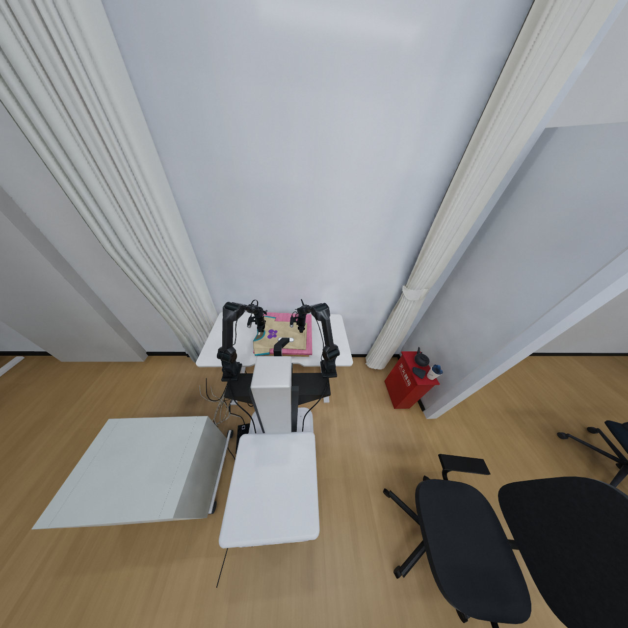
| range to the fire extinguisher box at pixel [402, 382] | 1.82 m. |
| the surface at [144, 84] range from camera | 0.86 m. |
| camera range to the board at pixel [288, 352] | 1.41 m. |
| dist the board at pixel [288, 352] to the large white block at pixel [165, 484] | 0.95 m. |
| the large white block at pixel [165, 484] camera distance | 0.96 m. |
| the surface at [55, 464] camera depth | 1.44 m. |
